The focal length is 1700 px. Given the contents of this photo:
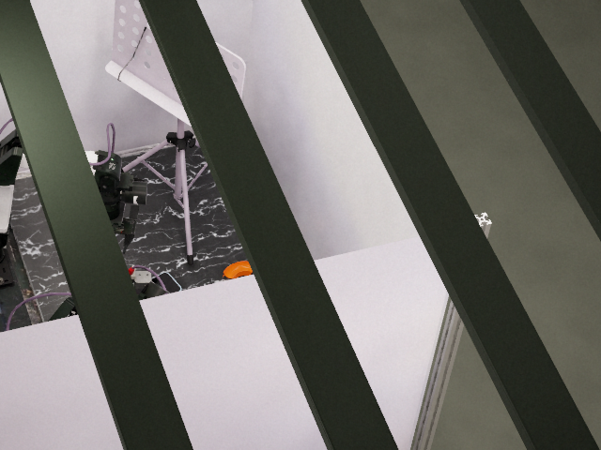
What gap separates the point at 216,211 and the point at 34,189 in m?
0.49

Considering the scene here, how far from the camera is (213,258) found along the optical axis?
4462mm

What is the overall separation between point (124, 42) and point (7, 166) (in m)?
0.43

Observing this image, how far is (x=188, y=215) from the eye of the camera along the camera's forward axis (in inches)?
173.21

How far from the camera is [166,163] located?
15.289 feet

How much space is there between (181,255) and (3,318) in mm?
496

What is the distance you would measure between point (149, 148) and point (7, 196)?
669 mm

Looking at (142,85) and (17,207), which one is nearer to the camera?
(142,85)

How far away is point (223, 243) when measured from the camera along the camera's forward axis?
14.754 feet

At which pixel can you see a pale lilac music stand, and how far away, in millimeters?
[152,79], 4218 millimeters

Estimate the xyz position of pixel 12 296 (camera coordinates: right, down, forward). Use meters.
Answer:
(-0.734, 0.183, 4.335)

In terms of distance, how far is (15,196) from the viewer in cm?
454.4

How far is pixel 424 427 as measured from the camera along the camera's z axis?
12.994ft

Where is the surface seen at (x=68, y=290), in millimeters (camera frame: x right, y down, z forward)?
(-596, 167, 4359)

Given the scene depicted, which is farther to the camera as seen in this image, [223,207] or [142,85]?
[223,207]

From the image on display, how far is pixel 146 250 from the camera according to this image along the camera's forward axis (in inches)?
175.61

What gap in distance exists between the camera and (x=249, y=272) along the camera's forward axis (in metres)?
4.42

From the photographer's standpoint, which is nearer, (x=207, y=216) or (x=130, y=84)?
(x=130, y=84)
